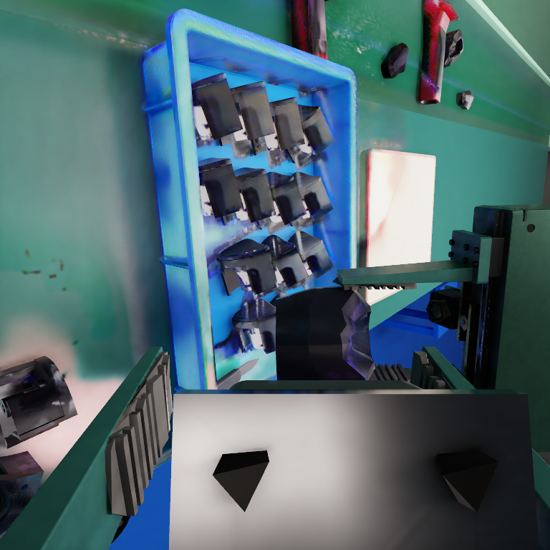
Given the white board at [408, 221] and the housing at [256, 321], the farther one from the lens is the white board.
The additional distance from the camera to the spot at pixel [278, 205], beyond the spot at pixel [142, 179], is 9.4 cm.
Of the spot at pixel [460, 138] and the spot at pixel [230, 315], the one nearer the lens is the spot at pixel [230, 315].
